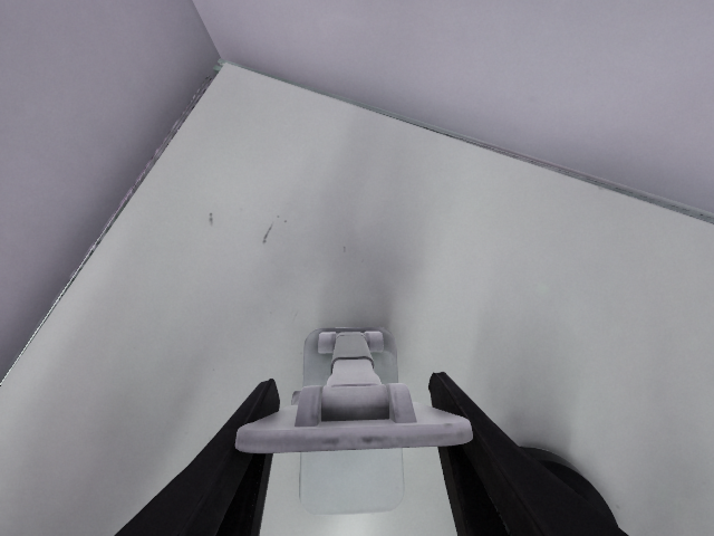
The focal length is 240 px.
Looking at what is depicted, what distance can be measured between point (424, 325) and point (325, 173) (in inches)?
7.55

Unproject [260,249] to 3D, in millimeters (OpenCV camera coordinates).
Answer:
(-99, -19, 242)

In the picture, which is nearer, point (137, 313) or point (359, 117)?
point (137, 313)

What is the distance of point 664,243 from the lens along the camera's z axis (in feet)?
0.81

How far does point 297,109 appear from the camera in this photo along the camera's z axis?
28.4 cm

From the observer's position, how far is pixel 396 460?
0.510ft

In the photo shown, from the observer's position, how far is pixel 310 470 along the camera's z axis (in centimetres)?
15.2

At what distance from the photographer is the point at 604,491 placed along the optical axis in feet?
0.64

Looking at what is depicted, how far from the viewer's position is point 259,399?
0.08 metres

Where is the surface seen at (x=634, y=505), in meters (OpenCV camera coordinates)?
(0.227, 0.194, 0.194)

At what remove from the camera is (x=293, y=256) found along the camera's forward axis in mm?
241

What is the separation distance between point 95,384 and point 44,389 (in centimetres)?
4.4

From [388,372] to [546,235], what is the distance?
0.22 metres

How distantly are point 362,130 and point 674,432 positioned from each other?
414mm

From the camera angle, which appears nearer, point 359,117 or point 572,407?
point 572,407

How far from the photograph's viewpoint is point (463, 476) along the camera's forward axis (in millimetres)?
76

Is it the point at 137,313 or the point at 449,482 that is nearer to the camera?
the point at 449,482

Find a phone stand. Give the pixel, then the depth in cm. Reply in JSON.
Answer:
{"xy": [351, 432], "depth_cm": 5.7}
